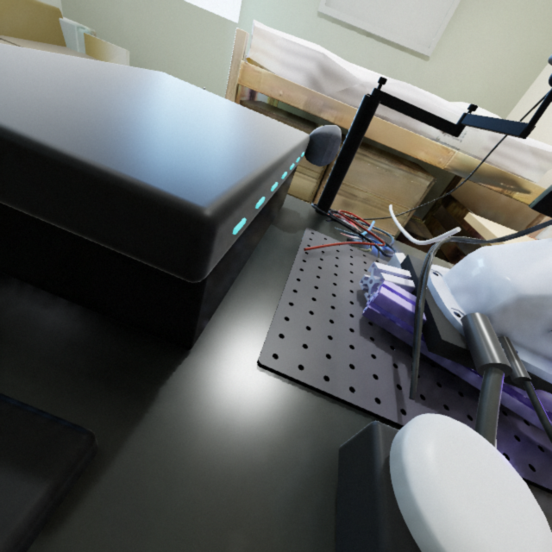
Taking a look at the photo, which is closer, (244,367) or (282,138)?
(244,367)

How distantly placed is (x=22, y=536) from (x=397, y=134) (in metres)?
1.862

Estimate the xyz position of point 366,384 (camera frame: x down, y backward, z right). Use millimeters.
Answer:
(103, -242, 87)

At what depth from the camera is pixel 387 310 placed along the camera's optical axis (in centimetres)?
29.0

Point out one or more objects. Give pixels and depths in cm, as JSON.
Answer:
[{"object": "large dark box", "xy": [113, 130], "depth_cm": 16.0}]

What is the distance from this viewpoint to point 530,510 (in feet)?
0.380

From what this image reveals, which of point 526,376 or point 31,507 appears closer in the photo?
point 31,507

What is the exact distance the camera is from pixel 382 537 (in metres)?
0.121

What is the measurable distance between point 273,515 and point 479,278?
29.0cm

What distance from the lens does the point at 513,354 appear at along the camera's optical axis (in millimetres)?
240

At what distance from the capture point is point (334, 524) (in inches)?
6.22

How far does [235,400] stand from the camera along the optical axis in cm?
19.6

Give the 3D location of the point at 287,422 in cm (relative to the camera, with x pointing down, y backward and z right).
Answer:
(11.3, -19.6, 0.9)

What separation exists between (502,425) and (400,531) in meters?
0.217

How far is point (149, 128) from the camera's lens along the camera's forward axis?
0.611ft

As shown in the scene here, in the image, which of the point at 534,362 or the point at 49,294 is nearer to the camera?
the point at 49,294

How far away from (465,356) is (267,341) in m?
0.192

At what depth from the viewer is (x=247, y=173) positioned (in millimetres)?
180
